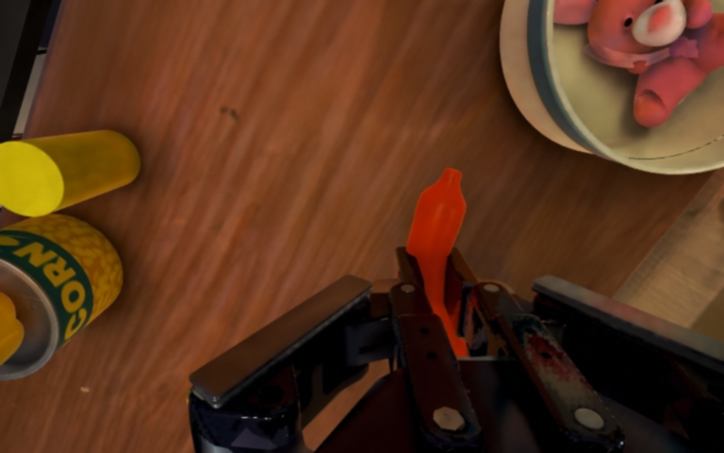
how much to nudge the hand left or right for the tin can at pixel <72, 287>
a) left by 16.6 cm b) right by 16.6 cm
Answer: a) left by 16.6 cm
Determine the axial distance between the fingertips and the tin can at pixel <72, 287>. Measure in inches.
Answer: 0.4 in
